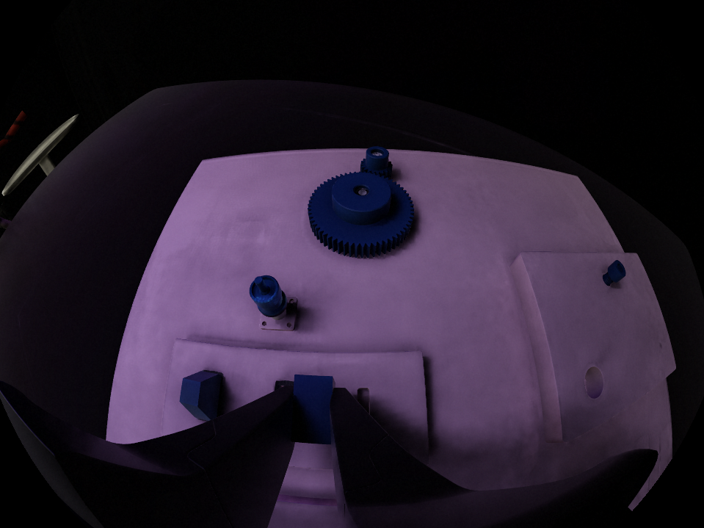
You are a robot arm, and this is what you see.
Prompt: distance from camera to the blue round disc seen at (333, 206)? Round it. Answer in a sentence.
Response: The depth at the blue round disc seen at (333, 206) is 14 cm.

Prompt: distance from camera to the blue cylindrical connector seen at (266, 292)? Round it. Answer in a sentence.
Response: The depth at the blue cylindrical connector seen at (266, 292) is 10 cm.

Prompt: distance from camera to the small blue toothed cylinder? Round it. Answer in a sentence.
Response: The depth at the small blue toothed cylinder is 16 cm.

